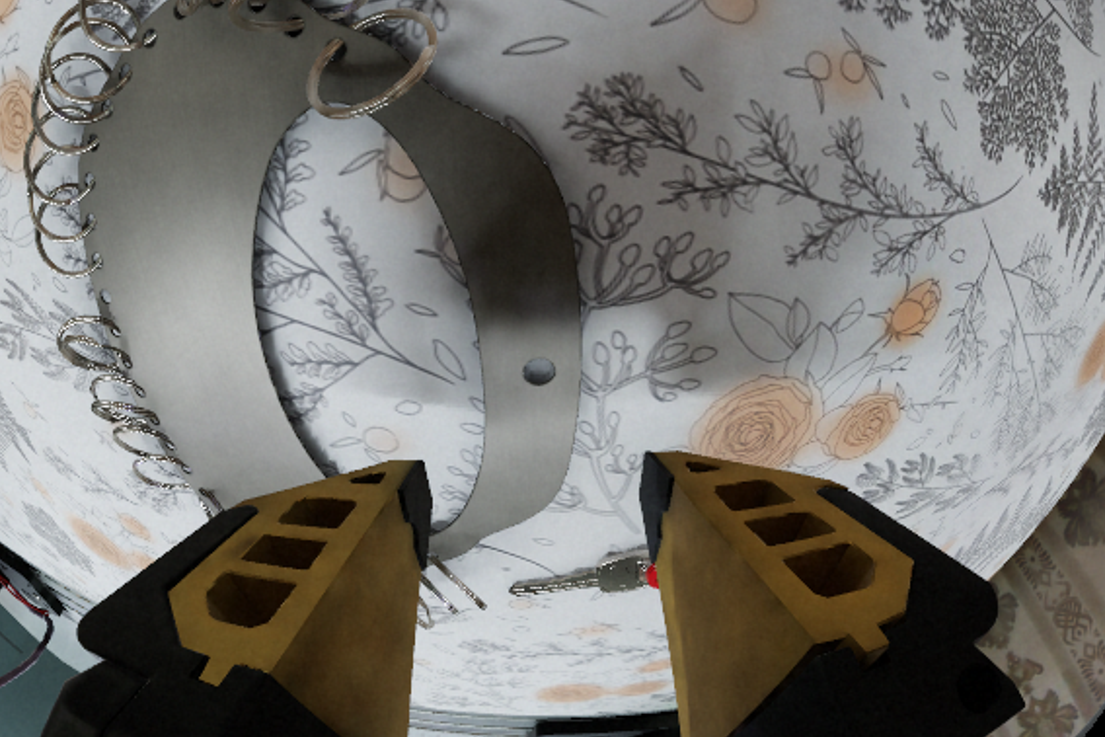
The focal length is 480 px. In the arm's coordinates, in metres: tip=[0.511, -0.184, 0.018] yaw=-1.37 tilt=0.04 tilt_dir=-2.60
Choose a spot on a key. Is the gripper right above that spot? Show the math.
Key: at (622, 564)
Where the gripper would land: (536, 426)
Gap right in the picture: about 0.026 m
Gap up in the picture: about -0.061 m
Picture right, in the arm's axes = (cos(yaw), sin(yaw)) = (cos(-1.37), sin(-1.37)) = (0.199, -0.980)
Picture up, in the arm's axes = (-sin(yaw), cos(yaw)) = (0.980, 0.199)
Move = gap right * picture right + gap up * picture up = 0.026 * (0.199, -0.980) + (-0.061) * (0.980, 0.199) = (-0.055, -0.038) m
Goal = tip + move = (0.511, -0.184) + (-0.055, -0.038) = (0.456, -0.222) m
Distance to move = sqrt((-0.055)^2 + (-0.038)^2) = 0.067 m
Lined up (within 0.02 m)? 0.067 >= 0.02, so no
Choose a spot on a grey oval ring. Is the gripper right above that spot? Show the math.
Grey oval ring: at (186, 166)
Where the gripper would land: (536, 426)
Gap right in the picture: about -0.068 m
Gap up in the picture: about 0.065 m
Picture right, in the arm's axes = (cos(yaw), sin(yaw)) = (cos(-1.37), sin(-1.37)) = (0.199, -0.980)
Picture up, in the arm's axes = (-sin(yaw), cos(yaw)) = (0.980, 0.199)
Move = gap right * picture right + gap up * picture up = -0.068 * (0.199, -0.980) + 0.065 * (0.980, 0.199) = (0.050, 0.080) m
Goal = tip + move = (0.511, -0.184) + (0.050, 0.080) = (0.561, -0.104) m
Distance to move = sqrt(0.050^2 + 0.080^2) = 0.094 m
Lined up (within 0.02 m)? 0.094 >= 0.02, so no
